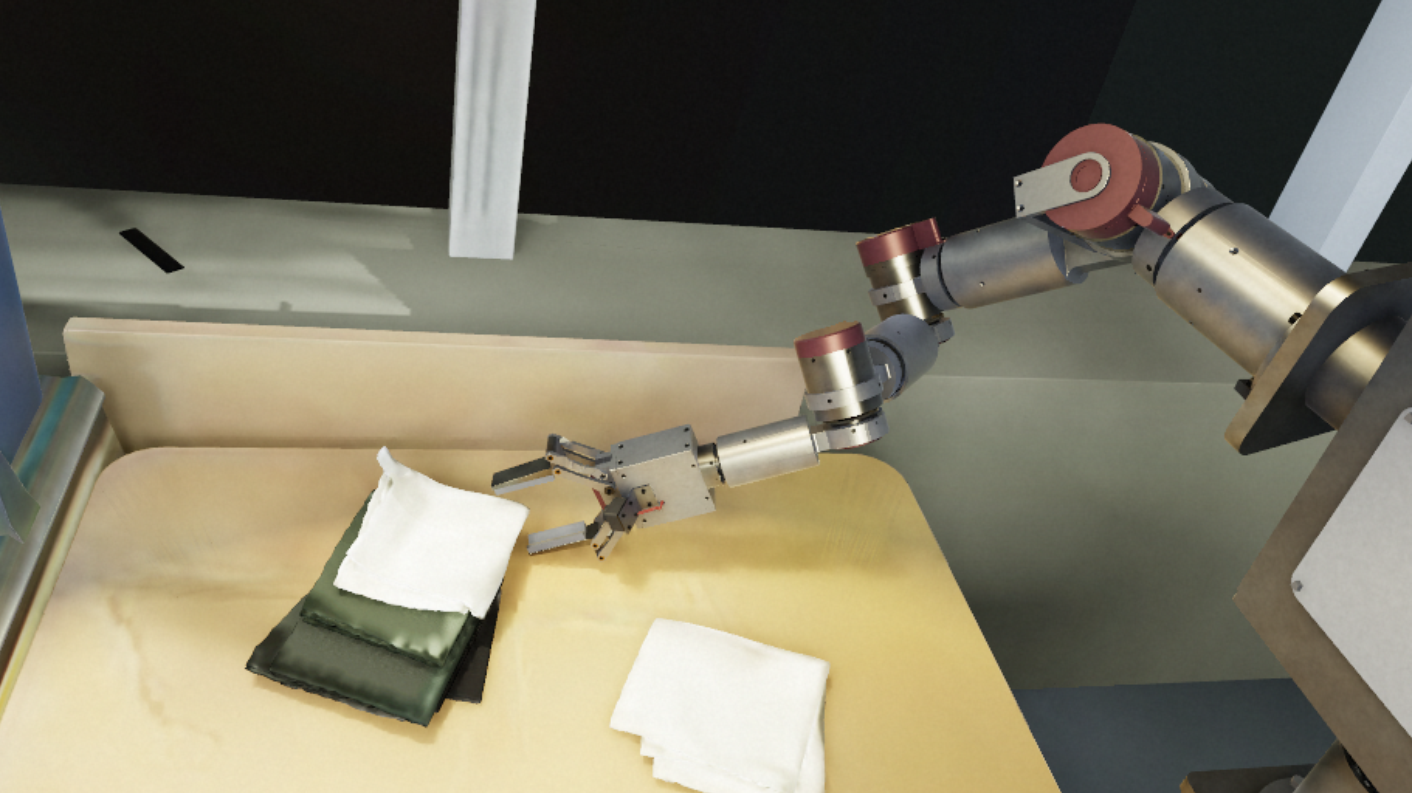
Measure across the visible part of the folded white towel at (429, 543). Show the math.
Actual size ≈ 13.6 cm
Edges: (364, 518), (503, 572)
Size in pixels = √((503 − 364)² + (572 − 518)²) = 149 px
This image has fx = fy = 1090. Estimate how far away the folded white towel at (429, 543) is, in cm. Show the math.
Distance from the camera = focal length × actual size ÷ size in pixels = 1090 × 13.6 ÷ 149 = 99.5 cm
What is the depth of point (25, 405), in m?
1.022
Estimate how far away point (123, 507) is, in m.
1.091
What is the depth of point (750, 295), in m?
1.659
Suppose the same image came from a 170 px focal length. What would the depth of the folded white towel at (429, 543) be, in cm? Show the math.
Distance from the camera = focal length × actual size ÷ size in pixels = 170 × 13.6 ÷ 149 = 15.5 cm
